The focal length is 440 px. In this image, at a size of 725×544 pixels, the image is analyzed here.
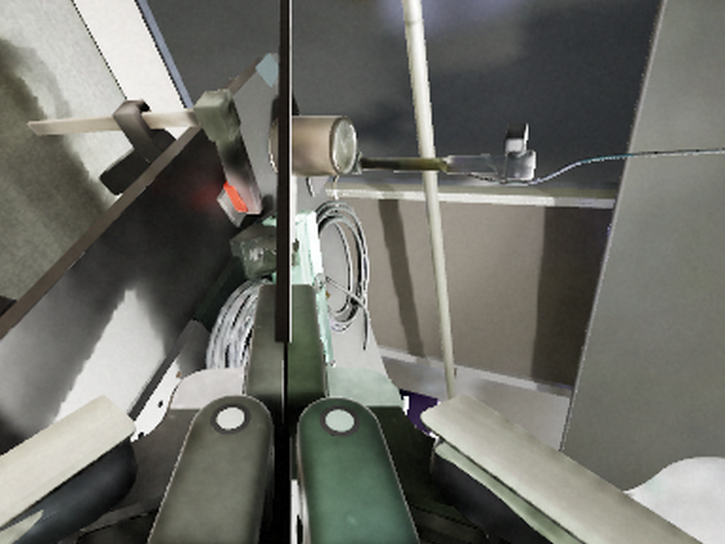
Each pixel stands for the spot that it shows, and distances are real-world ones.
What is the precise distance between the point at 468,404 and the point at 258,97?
0.407m

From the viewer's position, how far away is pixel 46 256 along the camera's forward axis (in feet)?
3.615

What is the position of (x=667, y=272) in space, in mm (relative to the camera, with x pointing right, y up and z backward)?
(733, 9, -1257)

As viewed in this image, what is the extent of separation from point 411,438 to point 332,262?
544mm

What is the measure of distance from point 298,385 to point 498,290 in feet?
5.473

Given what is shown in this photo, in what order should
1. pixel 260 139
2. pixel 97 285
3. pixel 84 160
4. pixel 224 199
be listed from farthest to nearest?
1. pixel 84 160
2. pixel 260 139
3. pixel 224 199
4. pixel 97 285

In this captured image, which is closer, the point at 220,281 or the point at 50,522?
the point at 50,522

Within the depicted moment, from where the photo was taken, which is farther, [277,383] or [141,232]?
[141,232]

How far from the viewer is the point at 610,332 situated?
4.845ft

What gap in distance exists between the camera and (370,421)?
0.066 meters

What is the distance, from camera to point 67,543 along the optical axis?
2.09 inches

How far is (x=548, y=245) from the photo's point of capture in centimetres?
146.4

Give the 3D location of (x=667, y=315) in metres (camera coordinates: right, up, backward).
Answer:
(0.790, -0.107, -1.362)

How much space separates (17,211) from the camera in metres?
1.012

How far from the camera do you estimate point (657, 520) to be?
2.22 inches

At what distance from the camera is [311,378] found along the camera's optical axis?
7.5 cm

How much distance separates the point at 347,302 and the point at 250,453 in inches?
23.90
